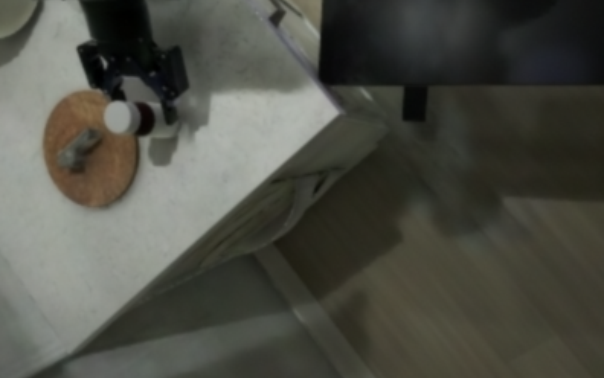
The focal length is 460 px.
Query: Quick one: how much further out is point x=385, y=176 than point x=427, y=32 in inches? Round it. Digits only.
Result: 32
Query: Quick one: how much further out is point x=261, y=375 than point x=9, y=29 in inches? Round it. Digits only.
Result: 17
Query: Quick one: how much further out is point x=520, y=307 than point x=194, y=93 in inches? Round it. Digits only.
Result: 30
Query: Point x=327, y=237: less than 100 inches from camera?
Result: Yes
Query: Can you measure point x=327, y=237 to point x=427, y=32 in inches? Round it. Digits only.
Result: 39
